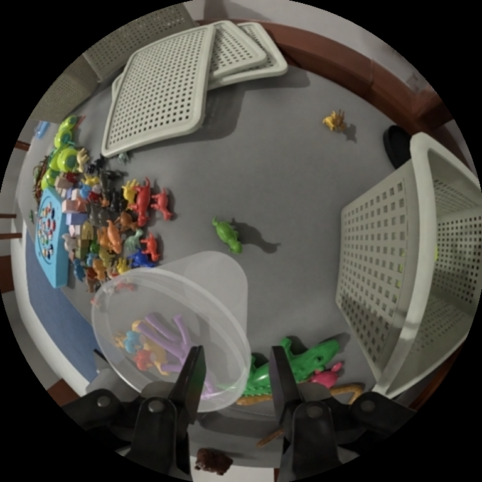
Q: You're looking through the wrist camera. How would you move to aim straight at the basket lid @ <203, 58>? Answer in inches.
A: 2.0 in to the left; 12.4 in up
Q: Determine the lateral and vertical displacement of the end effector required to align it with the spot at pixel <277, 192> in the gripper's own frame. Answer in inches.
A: 1.7 in to the right; 4.4 in up
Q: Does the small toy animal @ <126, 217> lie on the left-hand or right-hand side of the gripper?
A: Left
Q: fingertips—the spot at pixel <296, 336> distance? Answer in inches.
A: Approx. 6.0 in
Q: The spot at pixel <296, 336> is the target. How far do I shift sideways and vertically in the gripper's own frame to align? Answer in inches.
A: 3.0 in to the right; 2.7 in down
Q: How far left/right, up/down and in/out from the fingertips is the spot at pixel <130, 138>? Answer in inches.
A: 6.1 in to the left; 8.0 in up; 4.2 in forward
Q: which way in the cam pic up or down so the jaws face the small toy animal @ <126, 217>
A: Up
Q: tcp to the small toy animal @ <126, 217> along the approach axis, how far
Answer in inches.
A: Approx. 4.5 in
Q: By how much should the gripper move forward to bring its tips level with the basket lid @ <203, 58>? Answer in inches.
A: Approx. 2.8 in
